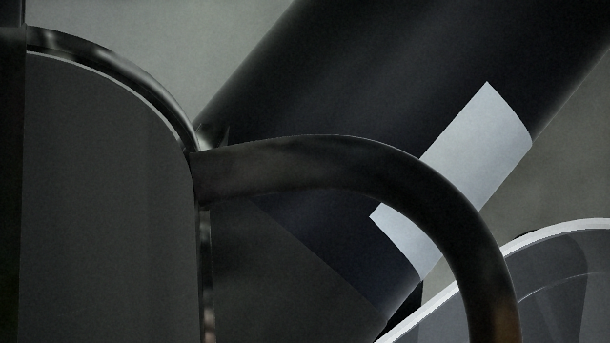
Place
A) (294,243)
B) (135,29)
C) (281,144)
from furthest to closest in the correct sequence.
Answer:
1. (135,29)
2. (294,243)
3. (281,144)

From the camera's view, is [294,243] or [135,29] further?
[135,29]

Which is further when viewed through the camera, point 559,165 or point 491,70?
point 559,165

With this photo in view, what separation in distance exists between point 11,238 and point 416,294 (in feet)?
0.682

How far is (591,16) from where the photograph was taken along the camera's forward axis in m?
0.558

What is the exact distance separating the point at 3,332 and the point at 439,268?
0.290 meters

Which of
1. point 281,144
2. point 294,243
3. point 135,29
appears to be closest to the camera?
point 281,144

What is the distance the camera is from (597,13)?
1.833ft

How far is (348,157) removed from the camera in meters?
0.492

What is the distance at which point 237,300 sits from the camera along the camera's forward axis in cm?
53.8

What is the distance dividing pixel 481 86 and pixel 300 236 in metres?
0.059

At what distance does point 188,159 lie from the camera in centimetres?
51.5

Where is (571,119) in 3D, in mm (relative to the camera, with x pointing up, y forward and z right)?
(16, 683, 82)

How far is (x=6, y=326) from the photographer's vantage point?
42.0cm

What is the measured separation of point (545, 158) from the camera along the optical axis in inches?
26.98

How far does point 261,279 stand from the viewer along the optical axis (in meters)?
0.539

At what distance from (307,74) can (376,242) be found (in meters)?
0.045

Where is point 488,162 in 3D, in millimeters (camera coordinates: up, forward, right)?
(2, 558, 46)

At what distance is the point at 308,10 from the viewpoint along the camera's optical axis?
1.839ft

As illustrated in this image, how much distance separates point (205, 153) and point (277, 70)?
0.060 m

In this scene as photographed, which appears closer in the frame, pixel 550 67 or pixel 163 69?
pixel 550 67

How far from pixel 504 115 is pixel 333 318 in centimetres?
6.7

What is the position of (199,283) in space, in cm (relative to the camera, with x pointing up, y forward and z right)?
(-2.5, 49.6, -2.4)
